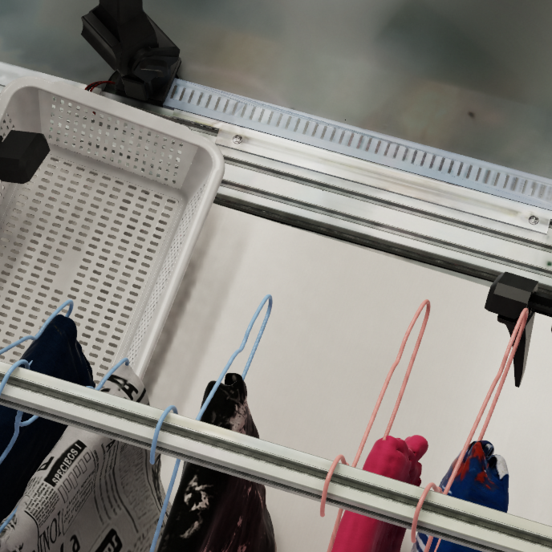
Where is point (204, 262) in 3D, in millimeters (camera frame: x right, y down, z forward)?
(-83, -15, 2435)

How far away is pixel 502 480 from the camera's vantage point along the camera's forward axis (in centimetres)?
196.5

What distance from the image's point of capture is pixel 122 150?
241.8 cm

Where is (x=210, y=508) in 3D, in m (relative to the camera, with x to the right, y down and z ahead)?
(-0.062, 0.221, 2.007)

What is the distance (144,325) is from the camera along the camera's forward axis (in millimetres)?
2327

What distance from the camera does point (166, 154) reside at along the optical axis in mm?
2398

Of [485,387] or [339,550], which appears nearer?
[339,550]

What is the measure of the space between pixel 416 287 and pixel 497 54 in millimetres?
319

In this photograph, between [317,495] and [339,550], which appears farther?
[339,550]

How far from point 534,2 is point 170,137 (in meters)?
0.496

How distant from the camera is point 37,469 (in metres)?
2.048

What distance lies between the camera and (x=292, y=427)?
2341 millimetres

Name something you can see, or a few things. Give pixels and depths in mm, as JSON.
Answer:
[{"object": "white plastic basket", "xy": [26, 113], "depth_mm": 2408}, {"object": "pink hanger", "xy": [522, 320], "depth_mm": 1977}]

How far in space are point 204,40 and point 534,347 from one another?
1.837ft

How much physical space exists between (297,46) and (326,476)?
87.9 cm

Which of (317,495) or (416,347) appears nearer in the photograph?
(317,495)

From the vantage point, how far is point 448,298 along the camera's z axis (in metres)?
2.392

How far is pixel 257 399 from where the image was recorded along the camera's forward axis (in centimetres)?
235.8
